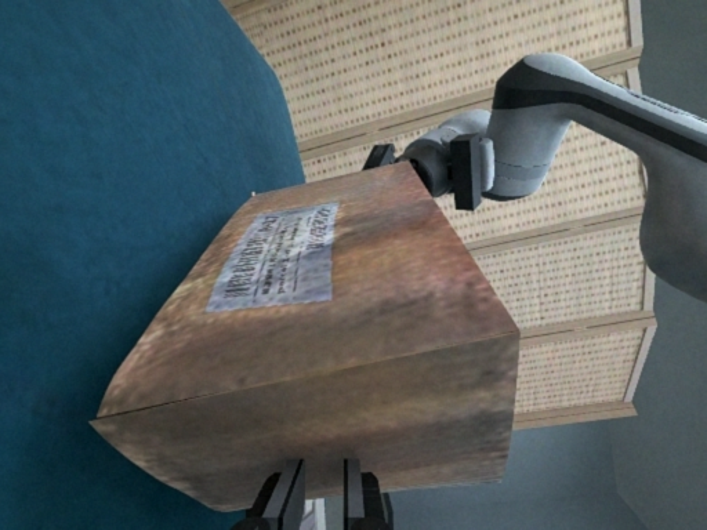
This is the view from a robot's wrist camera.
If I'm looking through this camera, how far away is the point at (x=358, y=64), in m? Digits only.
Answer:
0.999
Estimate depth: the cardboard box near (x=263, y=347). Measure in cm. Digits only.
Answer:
11.6
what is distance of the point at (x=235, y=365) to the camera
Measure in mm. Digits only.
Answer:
112
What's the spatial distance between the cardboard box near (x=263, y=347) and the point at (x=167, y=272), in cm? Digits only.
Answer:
14.1
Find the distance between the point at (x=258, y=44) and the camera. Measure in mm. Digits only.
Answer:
1024
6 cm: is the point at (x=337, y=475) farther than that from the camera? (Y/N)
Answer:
Y
